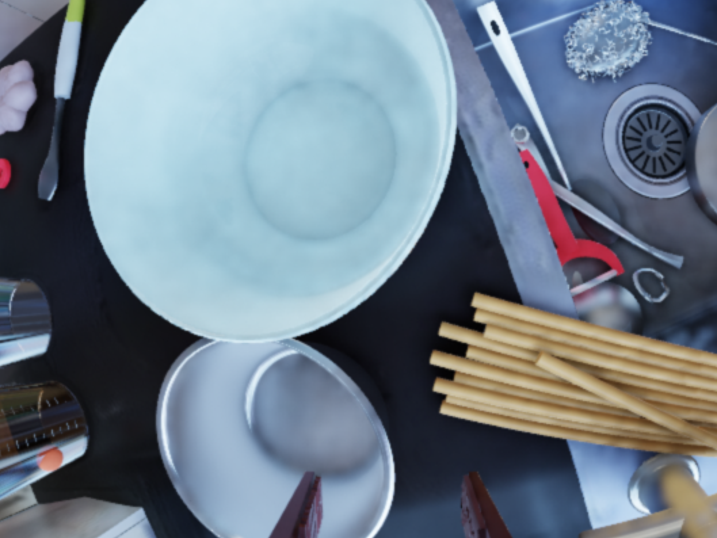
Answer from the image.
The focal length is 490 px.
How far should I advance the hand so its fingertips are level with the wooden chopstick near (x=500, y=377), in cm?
6 cm
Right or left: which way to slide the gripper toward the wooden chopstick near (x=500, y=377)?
right
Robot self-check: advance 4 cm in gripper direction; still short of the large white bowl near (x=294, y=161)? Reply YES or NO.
YES
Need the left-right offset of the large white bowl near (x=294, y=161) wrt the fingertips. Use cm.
left: 6 cm
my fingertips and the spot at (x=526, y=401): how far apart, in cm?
9 cm
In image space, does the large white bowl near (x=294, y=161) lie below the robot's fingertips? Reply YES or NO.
NO
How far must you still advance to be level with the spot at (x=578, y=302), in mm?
225 mm
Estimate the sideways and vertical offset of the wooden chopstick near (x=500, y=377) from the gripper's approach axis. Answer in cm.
right: 6 cm, up: 4 cm
